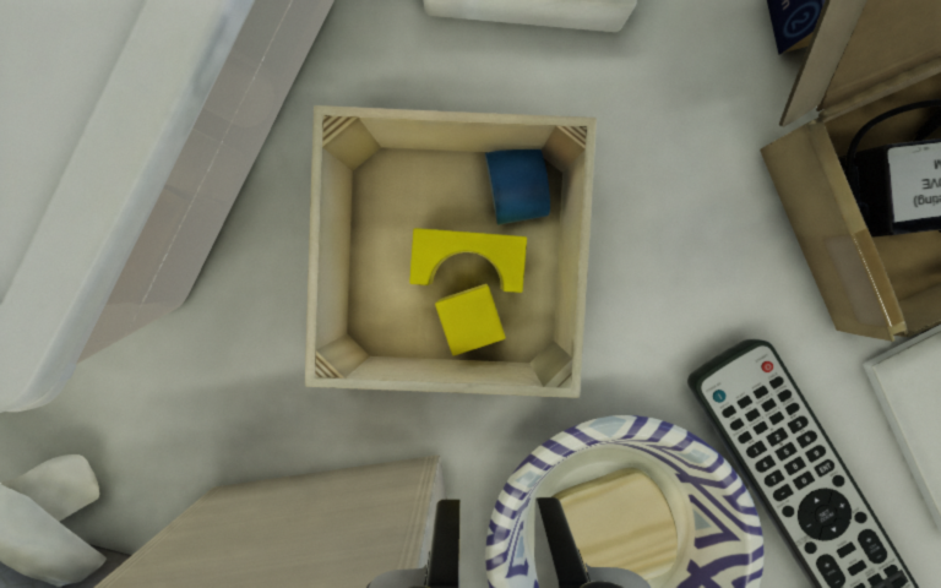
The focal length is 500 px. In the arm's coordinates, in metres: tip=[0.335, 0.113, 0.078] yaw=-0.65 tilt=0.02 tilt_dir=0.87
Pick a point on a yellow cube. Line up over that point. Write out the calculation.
Yellow cube: pixel (461, 328)
Going straight down, the gripper lands at: (482, 387)
Error right in the picture ≈ -0.012 m
Error up in the picture ≈ 0.040 m
Picture right, in the arm's axes = (cos(yaw), sin(yaw)) = (cos(-0.65), sin(-0.65)) = (0.796, -0.605)
Picture up, in the arm's axes = (-sin(yaw), cos(yaw)) = (0.605, 0.796)
Move = error right × picture right + error up × picture up = -0.012 × (0.796, -0.605) + 0.040 × (0.605, 0.796) = (0.015, 0.039) m
New position = tip + move = (0.335, 0.113) + (0.015, 0.039) = (0.350, 0.152) m
Length of the move = √(0.015² + 0.039²) = 0.042 m
Lined up already (within 0.02 m)? 0.042 ≥ 0.02, so no
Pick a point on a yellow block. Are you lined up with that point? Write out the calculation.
Yellow block: pixel (446, 245)
Going straight down, the gripper lands at: (482, 387)
Error right in the picture ≈ -0.019 m
Error up in the picture ≈ 0.085 m
Picture right, in the arm's axes = (cos(yaw), sin(yaw)) = (cos(-0.65), sin(-0.65)) = (0.796, -0.605)
Picture up, in the arm's axes = (-sin(yaw), cos(yaw)) = (0.605, 0.796)
Move = error right × picture right + error up × picture up = -0.019 × (0.796, -0.605) + 0.085 × (0.605, 0.796) = (0.036, 0.079) m
New position = tip + move = (0.335, 0.113) + (0.036, 0.079) = (0.371, 0.192) m
Length of the move = √(0.036² + 0.079²) = 0.087 m
Lined up (within 0.02 m)? 0.087 ≥ 0.02, so no
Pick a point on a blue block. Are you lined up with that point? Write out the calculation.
Blue block: pixel (511, 170)
Going straight down, the gripper lands at: (482, 387)
Error right in the picture ≈ 0.016 m
Error up in the picture ≈ 0.125 m
Picture right, in the arm's axes = (cos(yaw), sin(yaw)) = (cos(-0.65), sin(-0.65)) = (0.796, -0.605)
Picture up, in the arm's axes = (-sin(yaw), cos(yaw)) = (0.605, 0.796)
Move = error right × picture right + error up × picture up = 0.016 × (0.796, -0.605) + 0.125 × (0.605, 0.796) = (0.088, 0.090) m
New position = tip + move = (0.335, 0.113) + (0.088, 0.090) = (0.423, 0.203) m
Length of the move = √(0.088² + 0.090²) = 0.126 m
Lined up (within 0.02 m)? 0.126 ≥ 0.02, so no
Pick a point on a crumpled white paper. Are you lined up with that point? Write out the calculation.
Crumpled white paper: pixel (25, 506)
Going straight down, the gripper lands at: (482, 387)
Error right in the picture ≈ -0.237 m
Error up in the picture ≈ -0.050 m
Picture right, in the arm's axes = (cos(yaw), sin(yaw)) = (cos(-0.65), sin(-0.65)) = (0.796, -0.605)
Picture up, in the arm's axes = (-sin(yaw), cos(yaw)) = (0.605, 0.796)
Move = error right × picture right + error up × picture up = -0.237 × (0.796, -0.605) + (-0.050) × (0.605, 0.796) = (-0.219, 0.104) m
New position = tip + move = (0.335, 0.113) + (-0.219, 0.104) = (0.116, 0.217) m
Length of the move = √((-0.219)² + 0.104²) = 0.242 m
Lined up (within 0.02 m)? 0.242 ≥ 0.02, so no
